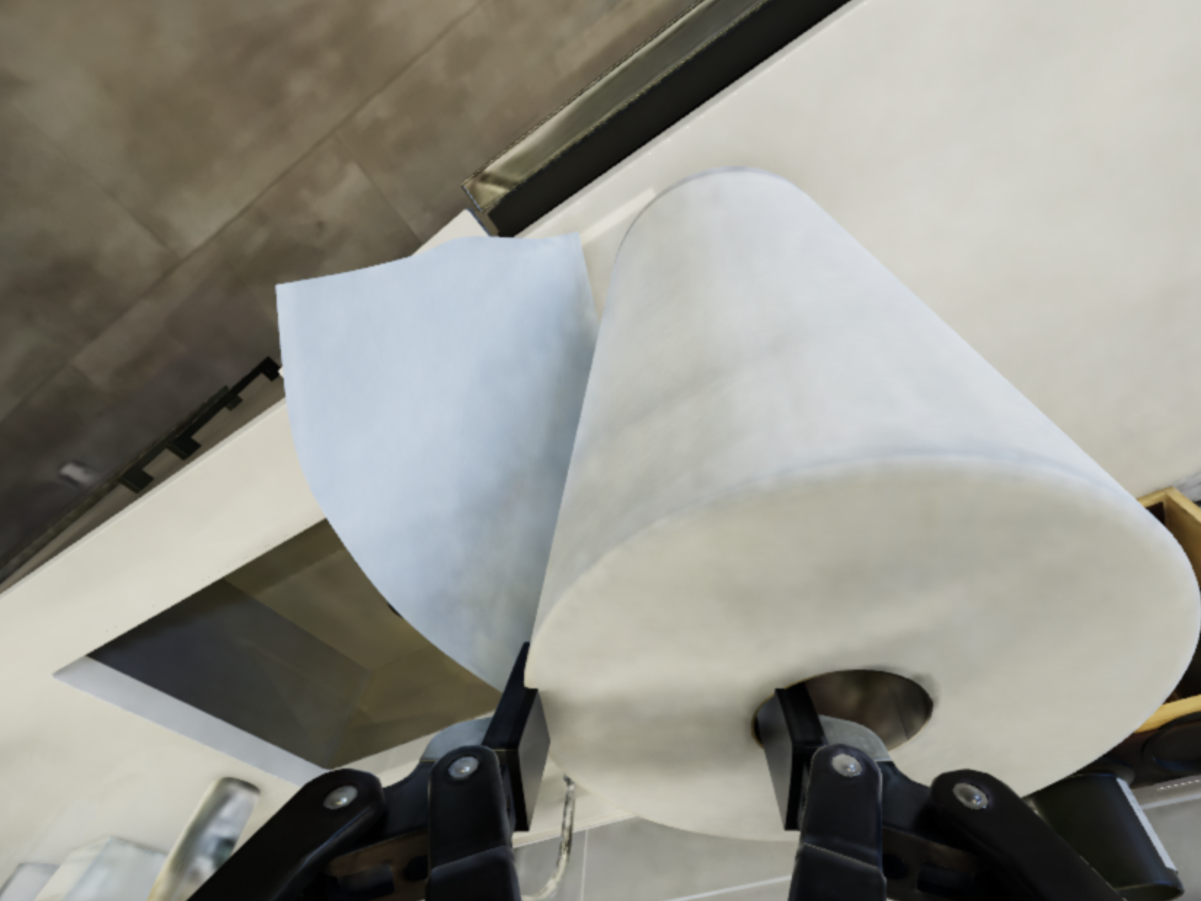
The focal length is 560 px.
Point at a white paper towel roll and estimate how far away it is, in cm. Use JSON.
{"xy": [770, 441], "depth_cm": 9.3}
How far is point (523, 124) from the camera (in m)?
1.036
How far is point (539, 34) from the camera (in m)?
0.954
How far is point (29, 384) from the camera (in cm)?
135.0
